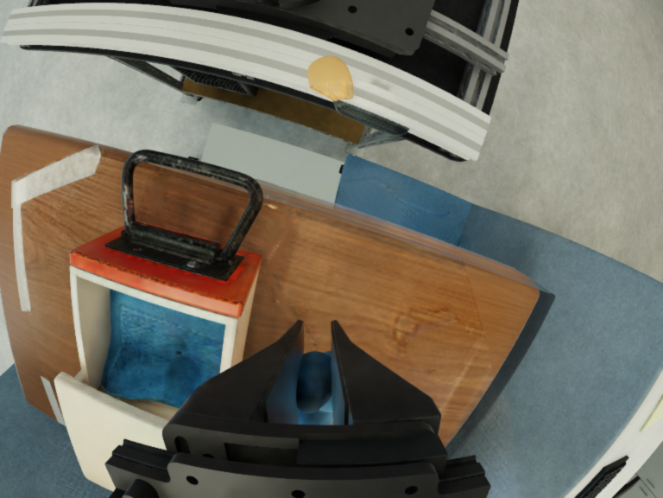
The camera is separated from pixel <304, 407> by 10.8 cm.
The distance of the drawer @ <205, 263> from pixel <304, 407> is about 11.1 cm.
Along the camera's viewing axis, the drawer @ <205, 263> is 18.0 cm out.
Of pixel <588, 475> and pixel <161, 175>, the camera is farther from pixel <588, 475>.
